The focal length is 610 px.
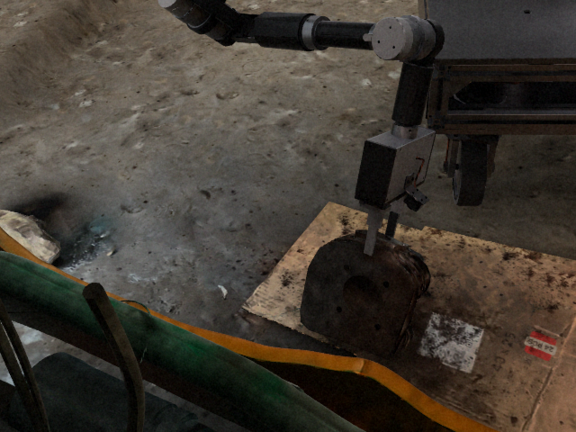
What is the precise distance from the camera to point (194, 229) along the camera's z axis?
4.034ft

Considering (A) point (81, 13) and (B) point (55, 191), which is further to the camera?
(A) point (81, 13)

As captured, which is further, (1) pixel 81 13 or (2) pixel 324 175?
(1) pixel 81 13

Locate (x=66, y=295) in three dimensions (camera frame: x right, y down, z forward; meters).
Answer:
(-0.156, 0.056, 0.434)

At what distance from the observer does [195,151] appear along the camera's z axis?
141.1cm

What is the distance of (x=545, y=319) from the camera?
99.0 cm

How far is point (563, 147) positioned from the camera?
1.31 metres

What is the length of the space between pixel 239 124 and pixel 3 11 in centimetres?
90.3

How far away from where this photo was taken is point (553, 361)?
0.93 meters

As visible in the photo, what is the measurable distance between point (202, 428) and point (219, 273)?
70.3 centimetres

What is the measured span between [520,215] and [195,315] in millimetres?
651

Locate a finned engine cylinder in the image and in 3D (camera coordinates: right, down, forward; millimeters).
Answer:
[374,295], at (130, 119, 909)

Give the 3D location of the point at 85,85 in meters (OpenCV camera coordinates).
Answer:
(-0.549, -0.356, 1.670)

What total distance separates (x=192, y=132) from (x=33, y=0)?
2.675ft

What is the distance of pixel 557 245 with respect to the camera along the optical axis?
1118 mm

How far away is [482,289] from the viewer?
1.04 metres

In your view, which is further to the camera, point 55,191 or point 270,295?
point 55,191

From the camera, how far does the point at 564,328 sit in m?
0.97
